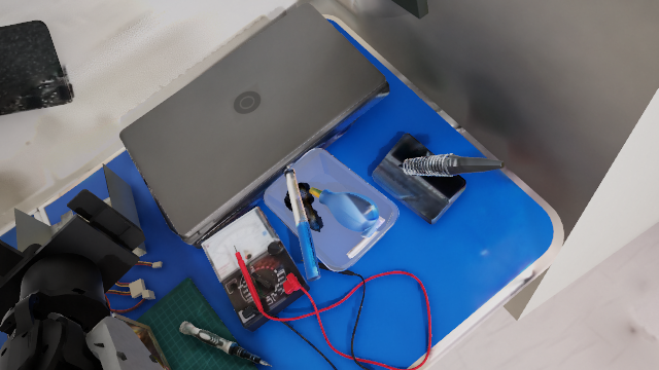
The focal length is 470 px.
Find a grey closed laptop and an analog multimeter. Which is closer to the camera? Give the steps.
Grey closed laptop: pixel (205, 126), depth ≈ 73.9 cm
Analog multimeter: pixel (269, 288), depth ≈ 60.5 cm
Depths: 60.5 < 73.9
Closer: analog multimeter
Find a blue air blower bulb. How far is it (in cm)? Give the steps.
Pixel: (365, 212)
Opposite edges: (325, 189), (377, 228)
Apparent size = sqrt((377 - 325)^2 + (228 - 189)^2) = 65 px
True size ≈ 9.3 cm
Depth = focal length * true size / apparent size = 470 * 9.3 / 65 = 67.2 cm
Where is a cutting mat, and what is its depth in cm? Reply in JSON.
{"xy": [189, 348], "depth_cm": 62.4}
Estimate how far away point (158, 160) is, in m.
0.73
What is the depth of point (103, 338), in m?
0.27
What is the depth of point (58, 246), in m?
0.37
